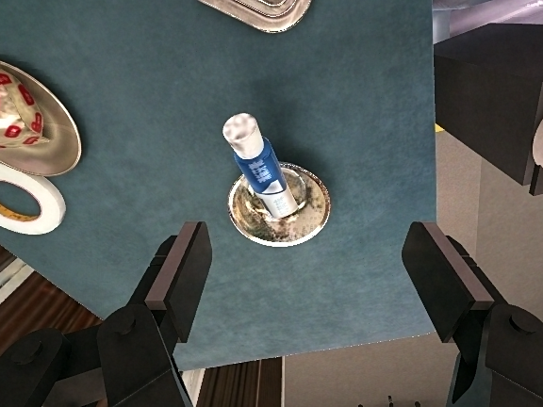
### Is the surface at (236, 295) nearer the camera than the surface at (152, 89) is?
No

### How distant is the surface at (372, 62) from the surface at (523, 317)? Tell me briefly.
approx 27.1 cm

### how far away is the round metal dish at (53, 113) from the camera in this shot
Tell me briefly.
I'd estimate 31.6 cm.

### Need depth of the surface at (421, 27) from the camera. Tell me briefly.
Somewhere near 24.4 cm.

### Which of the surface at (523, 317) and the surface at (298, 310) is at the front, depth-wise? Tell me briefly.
Going with the surface at (523, 317).

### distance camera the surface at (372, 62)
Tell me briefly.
Around 26.4 cm.

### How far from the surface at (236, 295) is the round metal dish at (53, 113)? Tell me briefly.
Best guess: 38.7 cm.

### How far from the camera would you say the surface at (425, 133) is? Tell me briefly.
Roughly 30.2 cm.

